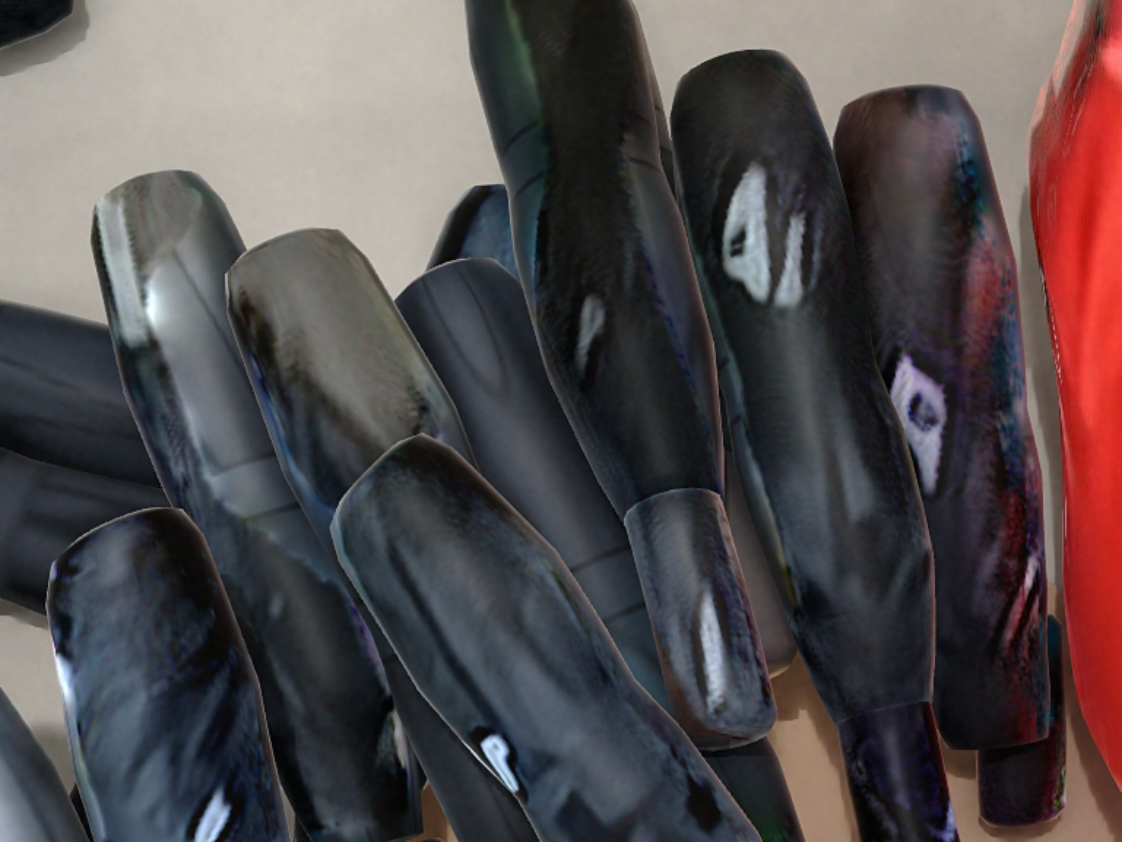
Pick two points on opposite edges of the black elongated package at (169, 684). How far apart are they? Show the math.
Actual size ≈ 5.5 cm
Endpoints: (61, 707), (254, 667)
Apparent size = √((254 − 61)² + (707 − 667)²) = 197 px
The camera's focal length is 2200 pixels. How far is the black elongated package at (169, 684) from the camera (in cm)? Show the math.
Distance = focal length × actual size ÷ apparent size = 2200 × 5.5 ÷ 197 = 61.4 cm
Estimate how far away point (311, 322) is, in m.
0.686
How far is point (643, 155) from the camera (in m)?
0.710
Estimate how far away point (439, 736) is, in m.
0.683
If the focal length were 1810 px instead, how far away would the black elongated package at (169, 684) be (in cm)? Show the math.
Distance = focal length × actual size ÷ apparent size = 1810 × 5.5 ÷ 197 = 50.5 cm
